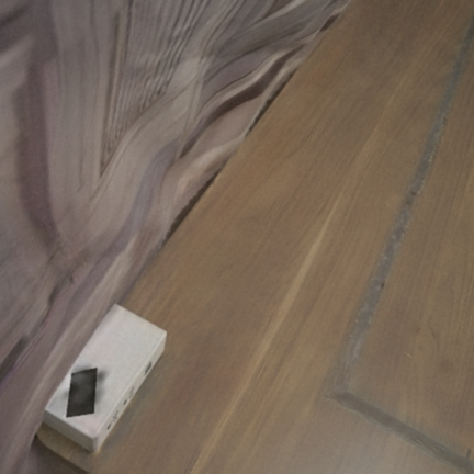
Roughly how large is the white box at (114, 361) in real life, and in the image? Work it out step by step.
Real span ≈ 14.3 cm
Opposite edges: (65, 435), (143, 319)
Apparent span = √((143 - 65)² + (435 - 319)²) = 140 px
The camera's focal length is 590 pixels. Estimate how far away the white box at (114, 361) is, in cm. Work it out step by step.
Distance = focal length × real span / apparent span = 590 × 14.3 / 140 = 60.3 cm
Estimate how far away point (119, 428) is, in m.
0.624
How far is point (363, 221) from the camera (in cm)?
86.9
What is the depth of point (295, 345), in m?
0.722
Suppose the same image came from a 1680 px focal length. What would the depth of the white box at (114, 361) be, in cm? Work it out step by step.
Distance = focal length × real span / apparent span = 1680 × 14.3 / 140 = 171.6 cm
